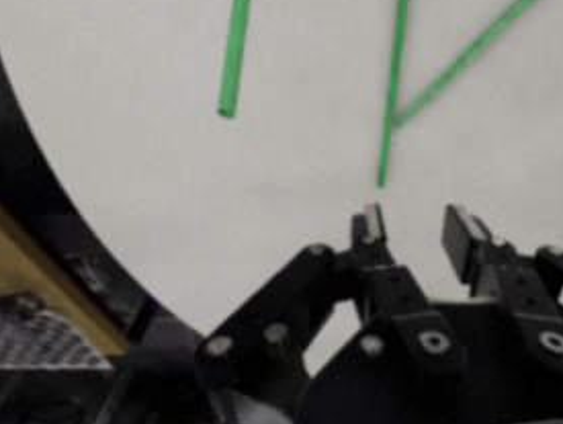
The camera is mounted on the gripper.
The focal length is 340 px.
- Checking: how far is point (228,390) from my camera right now (inches)? No need to be exact. Just the number.
= 3
- Where along the depth axis is point (508,338), counting from the camera (inches)? No need to be exact. Just the number.
= 3
- Estimate how far from the lens the green straw near (398,44) is. (Unit: inches) No need to be exact. Just the number.
= 12
- Could you estimate how far point (420,230) is from the camera (inches)? No need to be exact. Just the number.
= 17
- Straight-line distance, the green straw near (398,44) to point (228,390) (inches)? No need to be exact. Just the number.
= 13
- Give me the depth of point (172,101). (Unit: inches) No need to be exact. Just the number.
= 16
